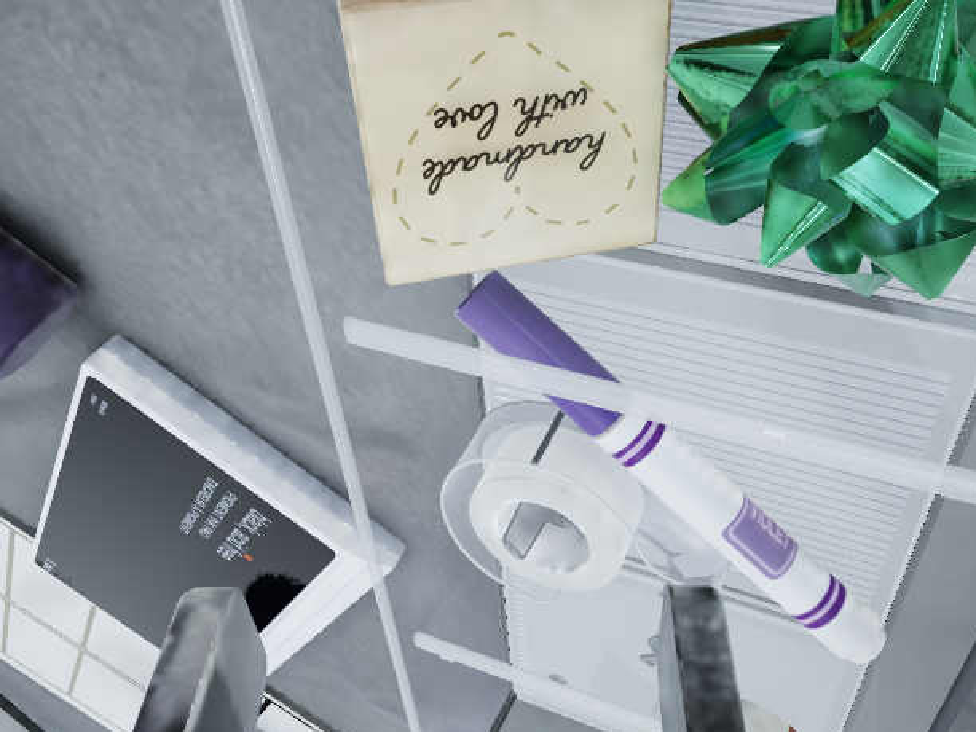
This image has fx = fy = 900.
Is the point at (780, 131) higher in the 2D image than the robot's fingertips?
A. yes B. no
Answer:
A.
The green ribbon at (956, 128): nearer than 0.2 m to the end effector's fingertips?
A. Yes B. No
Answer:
A.
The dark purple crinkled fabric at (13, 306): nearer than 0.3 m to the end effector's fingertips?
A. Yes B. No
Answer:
A.
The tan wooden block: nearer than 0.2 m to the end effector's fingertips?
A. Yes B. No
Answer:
A.
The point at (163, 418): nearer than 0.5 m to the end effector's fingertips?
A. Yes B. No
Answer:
A.
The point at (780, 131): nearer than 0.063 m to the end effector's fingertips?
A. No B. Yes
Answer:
A.
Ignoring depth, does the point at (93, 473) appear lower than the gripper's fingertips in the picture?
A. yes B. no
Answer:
B.
